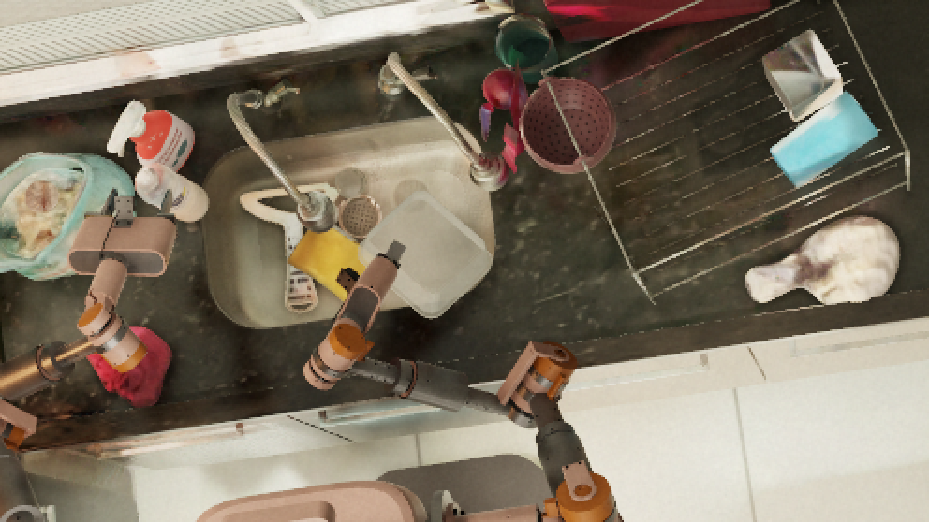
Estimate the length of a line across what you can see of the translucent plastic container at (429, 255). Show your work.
Real size ≈ 17.2 cm
Opposite edges: (384, 217), (467, 291)
Size in the image = √((467 - 384)² + (291 - 217)²) = 111 px
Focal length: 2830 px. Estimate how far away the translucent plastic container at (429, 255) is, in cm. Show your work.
Depth = focal length · real size / size in the image = 2830 · 17.2 / 111 = 438.5 cm
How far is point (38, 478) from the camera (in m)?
4.71
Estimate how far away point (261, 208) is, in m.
4.62
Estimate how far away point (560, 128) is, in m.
4.16
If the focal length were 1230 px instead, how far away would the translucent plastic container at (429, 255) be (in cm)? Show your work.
Depth = focal length · real size / size in the image = 1230 · 17.2 / 111 = 190.6 cm
